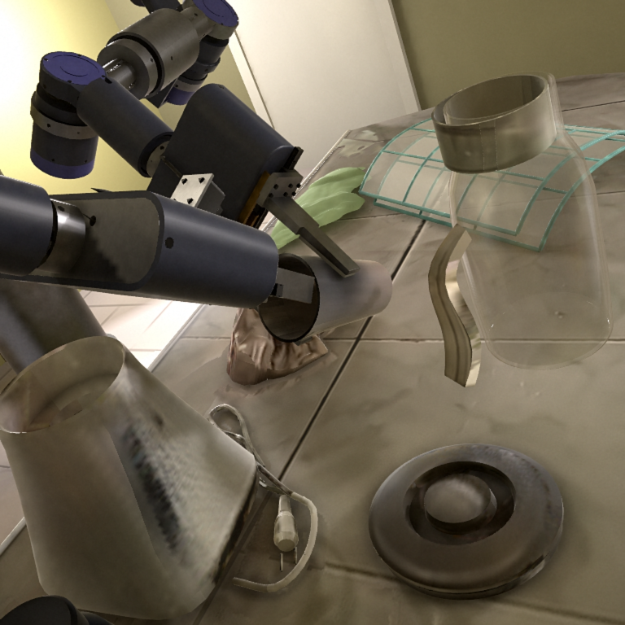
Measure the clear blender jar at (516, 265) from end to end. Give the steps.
Actual span ≈ 24.2 cm
Edges: (486, 78), (533, 369)
Span in pixels = sqrt((533 - 486)^2 + (369 - 78)^2) = 295 px
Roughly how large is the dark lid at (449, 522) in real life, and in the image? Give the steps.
Actual span ≈ 13.5 cm
Edges: (368, 522), (562, 522)
Span in pixels = 562 - 368 = 194 px
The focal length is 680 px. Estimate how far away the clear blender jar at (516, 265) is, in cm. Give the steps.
Distance from the camera = focal length * actual span / span in pixels = 680 * 24.2 / 295 = 55.8 cm
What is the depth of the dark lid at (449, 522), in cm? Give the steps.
Distance from the camera = focal length * actual span / span in pixels = 680 * 13.5 / 194 = 47.3 cm
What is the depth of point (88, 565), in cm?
50.3
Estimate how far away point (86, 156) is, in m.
0.651
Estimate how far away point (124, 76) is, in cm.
69.2
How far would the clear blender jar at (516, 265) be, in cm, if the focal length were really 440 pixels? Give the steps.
Distance from the camera = focal length * actual span / span in pixels = 440 * 24.2 / 295 = 36.1 cm
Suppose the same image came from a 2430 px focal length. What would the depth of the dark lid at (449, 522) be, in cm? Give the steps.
Distance from the camera = focal length * actual span / span in pixels = 2430 * 13.5 / 194 = 169.1 cm
